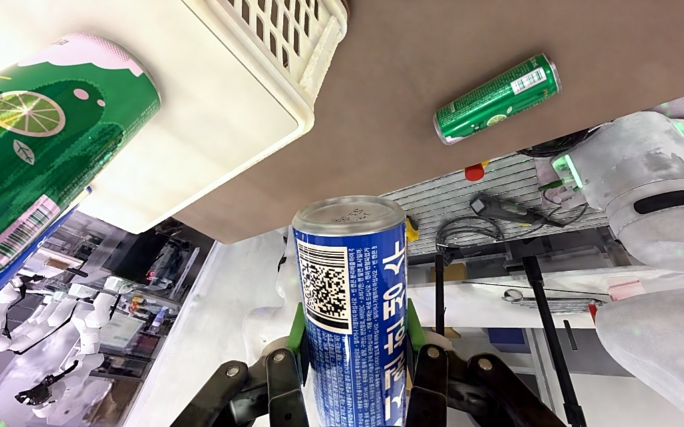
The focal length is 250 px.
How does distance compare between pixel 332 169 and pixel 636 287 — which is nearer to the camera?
pixel 332 169

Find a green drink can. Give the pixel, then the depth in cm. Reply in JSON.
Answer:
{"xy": [477, 104], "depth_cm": 31.3}

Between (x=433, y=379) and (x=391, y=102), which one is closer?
(x=433, y=379)

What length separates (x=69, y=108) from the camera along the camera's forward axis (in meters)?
0.119

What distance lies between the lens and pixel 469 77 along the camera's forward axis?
0.331 m

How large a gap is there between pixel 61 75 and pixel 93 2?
46 millimetres

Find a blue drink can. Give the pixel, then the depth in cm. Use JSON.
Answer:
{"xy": [350, 341], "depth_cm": 10.6}

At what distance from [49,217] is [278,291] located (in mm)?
715

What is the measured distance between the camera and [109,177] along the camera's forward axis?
0.265 metres

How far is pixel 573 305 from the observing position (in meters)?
0.851

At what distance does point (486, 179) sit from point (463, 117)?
0.363m

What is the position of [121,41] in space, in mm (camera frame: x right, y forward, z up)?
(-126, 145, 99)

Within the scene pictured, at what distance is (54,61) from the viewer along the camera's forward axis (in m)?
0.122

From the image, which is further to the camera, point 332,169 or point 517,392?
point 332,169

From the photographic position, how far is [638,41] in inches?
10.84

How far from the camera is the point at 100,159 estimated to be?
134 mm

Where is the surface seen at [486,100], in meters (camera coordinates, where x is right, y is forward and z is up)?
(0.175, 0.307, 0.137)

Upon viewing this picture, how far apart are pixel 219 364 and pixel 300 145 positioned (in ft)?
5.180

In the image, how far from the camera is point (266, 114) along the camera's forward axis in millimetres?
171
